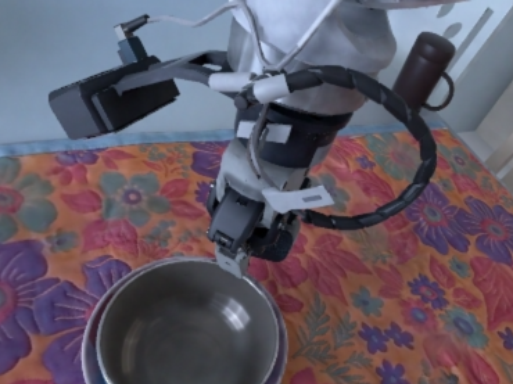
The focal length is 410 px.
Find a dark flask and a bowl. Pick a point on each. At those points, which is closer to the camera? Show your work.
Dark flask: pixel (408, 81), depth ≈ 68.5 cm
Bowl: pixel (165, 354), depth ≈ 32.7 cm
Compare the depths: 32.7 < 68.5
Closer: bowl
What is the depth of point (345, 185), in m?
0.55
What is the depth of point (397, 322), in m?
0.44
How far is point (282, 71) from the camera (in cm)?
17.6
